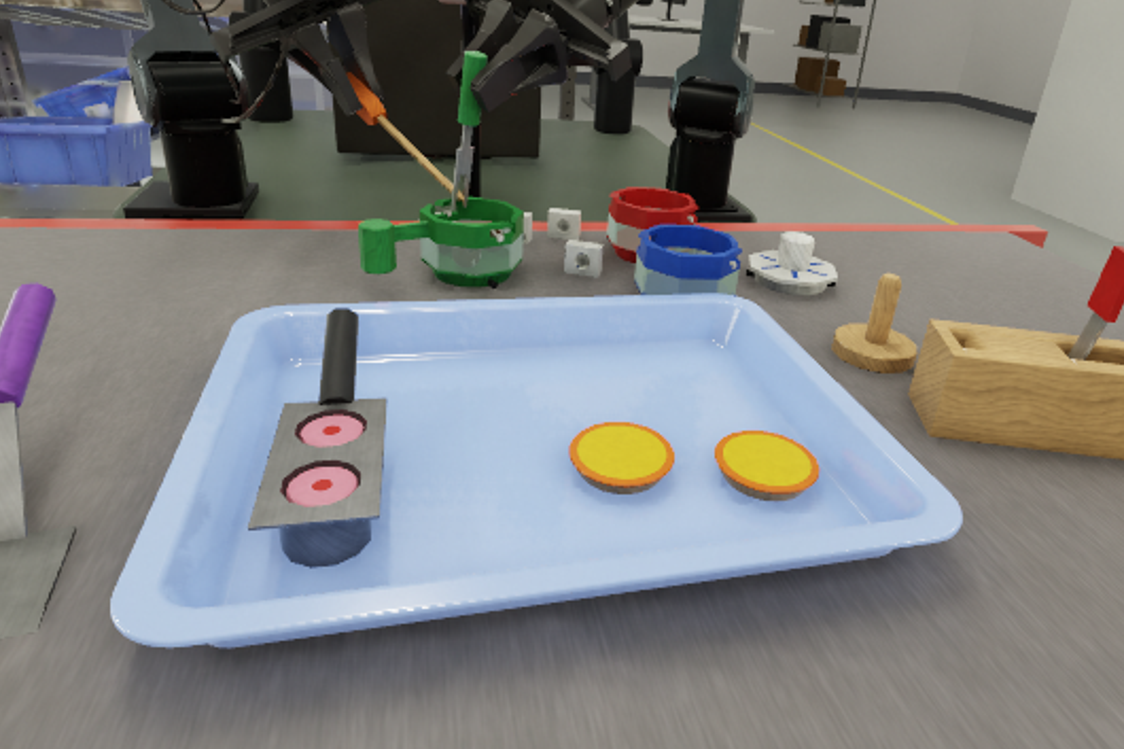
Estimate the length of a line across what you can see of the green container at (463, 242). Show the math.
Physical size ~ 12.4 cm
Edge pixels: (358, 235), (521, 244)
Apparent size = sqrt((521 - 358)**2 + (244 - 235)**2) = 163 px
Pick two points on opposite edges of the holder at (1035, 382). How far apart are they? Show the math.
Physical size ~ 7.4 cm
Edge pixels: (1046, 449), (1060, 333)
Apparent size = sqrt((1060 - 1046)**2 + (449 - 333)**2) = 117 px
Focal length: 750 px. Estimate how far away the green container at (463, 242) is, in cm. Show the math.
Depth = focal length * physical size / apparent size = 750 * 12.4 / 163 = 57.1 cm
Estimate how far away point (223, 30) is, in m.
0.580
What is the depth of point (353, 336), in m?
0.398
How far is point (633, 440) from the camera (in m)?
0.395
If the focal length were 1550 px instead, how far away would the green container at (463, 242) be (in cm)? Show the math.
Depth = focal length * physical size / apparent size = 1550 * 12.4 / 163 = 117.9 cm
